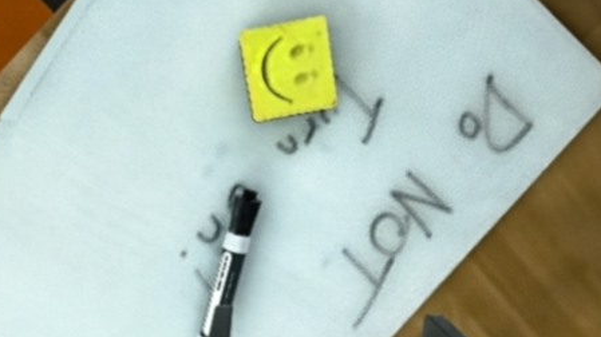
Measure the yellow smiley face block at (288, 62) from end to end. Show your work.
Actual span ≈ 5.1 cm
Opposite edges: (281, 22), (297, 114)
Span in pixels = √((297 − 281)² + (114 − 22)²) = 93 px
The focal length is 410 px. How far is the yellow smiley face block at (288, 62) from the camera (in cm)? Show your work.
Distance = focal length × actual span ÷ span in pixels = 410 × 5.1 ÷ 93 = 22.5 cm
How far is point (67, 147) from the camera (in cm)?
26.2
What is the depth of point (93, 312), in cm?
28.6
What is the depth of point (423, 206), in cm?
27.8
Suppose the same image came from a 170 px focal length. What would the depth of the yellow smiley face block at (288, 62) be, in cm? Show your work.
Distance = focal length × actual span ÷ span in pixels = 170 × 5.1 ÷ 93 = 9.3 cm
